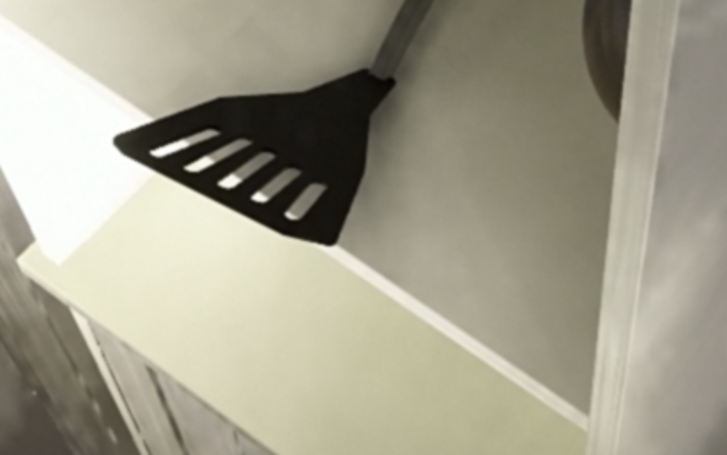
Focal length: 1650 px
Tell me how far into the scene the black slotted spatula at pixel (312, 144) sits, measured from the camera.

59.6 centimeters.

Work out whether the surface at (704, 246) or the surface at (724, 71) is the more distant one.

The surface at (704, 246).

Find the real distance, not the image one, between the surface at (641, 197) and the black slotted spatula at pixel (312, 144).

18.9 centimeters.

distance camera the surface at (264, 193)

63.1 centimeters.

